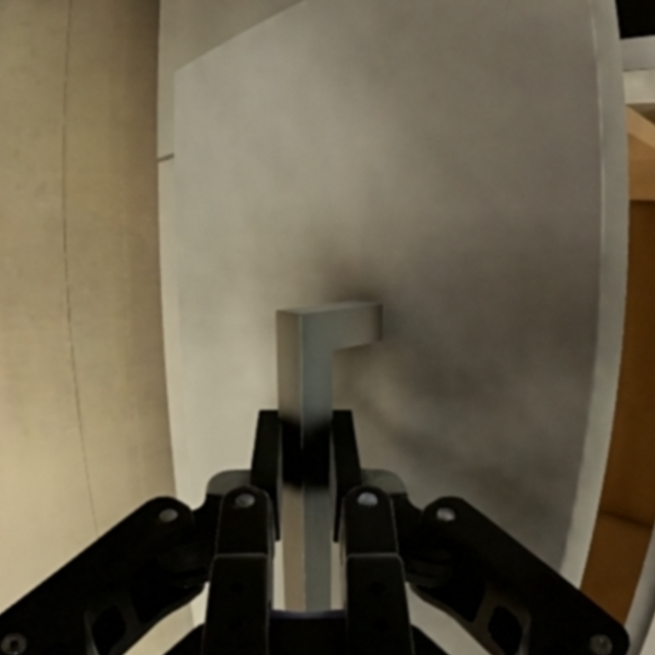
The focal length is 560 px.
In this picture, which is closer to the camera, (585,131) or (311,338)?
(585,131)

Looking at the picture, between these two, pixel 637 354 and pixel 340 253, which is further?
pixel 637 354

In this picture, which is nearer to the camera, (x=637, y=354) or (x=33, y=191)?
(x=637, y=354)

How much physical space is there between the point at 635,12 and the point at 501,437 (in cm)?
32.2

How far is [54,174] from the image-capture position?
616 millimetres

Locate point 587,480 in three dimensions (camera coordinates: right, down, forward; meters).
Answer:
(0.067, 0.038, 0.127)

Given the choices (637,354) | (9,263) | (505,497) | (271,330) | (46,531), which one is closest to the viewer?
(505,497)

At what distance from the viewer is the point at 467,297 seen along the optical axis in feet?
0.478

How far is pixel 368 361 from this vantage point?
0.584 ft

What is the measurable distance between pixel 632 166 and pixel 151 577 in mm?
322

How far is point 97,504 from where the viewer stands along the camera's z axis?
706 mm

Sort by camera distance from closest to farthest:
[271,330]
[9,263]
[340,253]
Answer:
[340,253], [271,330], [9,263]

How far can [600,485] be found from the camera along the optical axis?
13.6 cm

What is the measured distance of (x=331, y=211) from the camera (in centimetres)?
18.3

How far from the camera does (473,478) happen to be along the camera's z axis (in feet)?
0.492

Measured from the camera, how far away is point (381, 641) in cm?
8.7

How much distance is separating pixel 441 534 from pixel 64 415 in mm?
663

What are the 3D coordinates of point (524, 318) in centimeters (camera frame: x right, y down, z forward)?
(4.9, -0.2, 13.3)

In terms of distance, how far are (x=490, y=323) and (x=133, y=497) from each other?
725mm

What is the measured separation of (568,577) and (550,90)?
127mm

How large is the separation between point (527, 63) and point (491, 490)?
4.44 inches

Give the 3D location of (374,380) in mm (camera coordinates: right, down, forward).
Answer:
(15, 17, 177)

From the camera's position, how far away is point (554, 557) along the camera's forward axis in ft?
0.428
